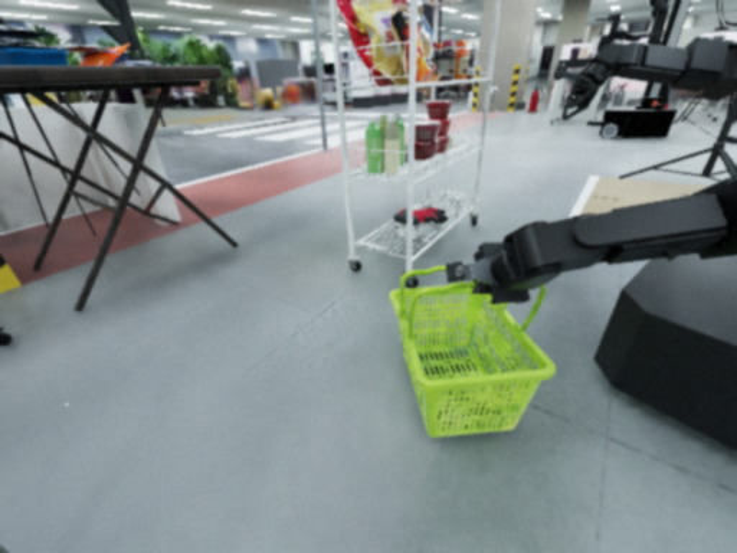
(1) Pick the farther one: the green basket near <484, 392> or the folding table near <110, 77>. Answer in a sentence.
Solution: Comparing the green basket near <484, 392> with the folding table near <110, 77>, the object at greater depth is the folding table.
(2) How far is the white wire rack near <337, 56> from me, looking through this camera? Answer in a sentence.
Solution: From the look of it, the white wire rack near <337, 56> is 98.4 centimetres from the camera.
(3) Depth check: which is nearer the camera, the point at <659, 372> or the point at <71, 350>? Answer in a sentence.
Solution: In this photo, of the point at <659, 372> and the point at <71, 350>, the one closer to the camera is the point at <659, 372>.
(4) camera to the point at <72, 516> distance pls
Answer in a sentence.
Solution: The point at <72, 516> sits 61.0 centimetres from the camera.
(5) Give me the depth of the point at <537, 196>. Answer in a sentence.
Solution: The point at <537, 196> sits 206.2 centimetres from the camera.
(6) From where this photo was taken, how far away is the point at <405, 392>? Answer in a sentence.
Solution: The distance between the lens and the point at <405, 392> is 82.1 centimetres.
